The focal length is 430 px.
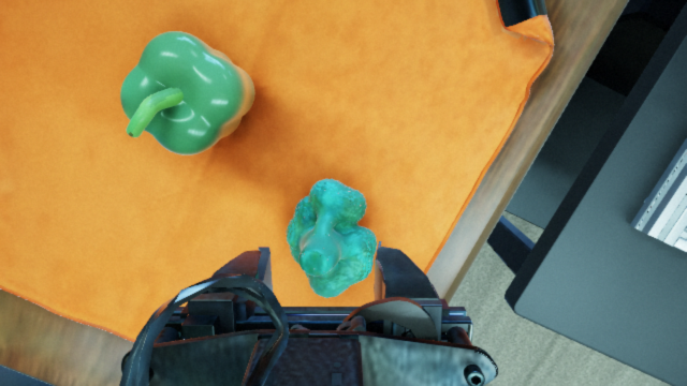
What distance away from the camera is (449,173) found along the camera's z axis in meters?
0.229

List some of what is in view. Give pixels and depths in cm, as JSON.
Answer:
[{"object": "green bell pepper", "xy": [196, 101], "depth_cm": 16.9}, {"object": "teal-green vegetable", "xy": [319, 248], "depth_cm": 18.8}]

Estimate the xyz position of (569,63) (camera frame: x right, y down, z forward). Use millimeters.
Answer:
(114, -65, 217)

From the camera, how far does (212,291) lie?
0.266 feet

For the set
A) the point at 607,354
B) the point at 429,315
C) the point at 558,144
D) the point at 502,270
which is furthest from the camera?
the point at 502,270

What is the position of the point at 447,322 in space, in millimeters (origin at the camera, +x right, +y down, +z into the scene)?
(32, 40, 133)

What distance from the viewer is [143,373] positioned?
0.068 m

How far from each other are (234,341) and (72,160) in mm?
174

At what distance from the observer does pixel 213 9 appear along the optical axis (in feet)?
0.695

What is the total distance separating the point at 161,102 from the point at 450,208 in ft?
0.497

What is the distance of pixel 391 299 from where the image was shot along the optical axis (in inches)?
4.83

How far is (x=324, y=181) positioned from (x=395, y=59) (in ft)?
0.233

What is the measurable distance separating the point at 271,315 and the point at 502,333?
114.4cm

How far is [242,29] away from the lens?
214 millimetres

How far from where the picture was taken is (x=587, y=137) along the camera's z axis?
0.829 meters

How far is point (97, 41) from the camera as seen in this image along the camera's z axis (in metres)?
0.217

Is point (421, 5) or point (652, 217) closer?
point (421, 5)

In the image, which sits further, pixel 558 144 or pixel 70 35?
pixel 558 144
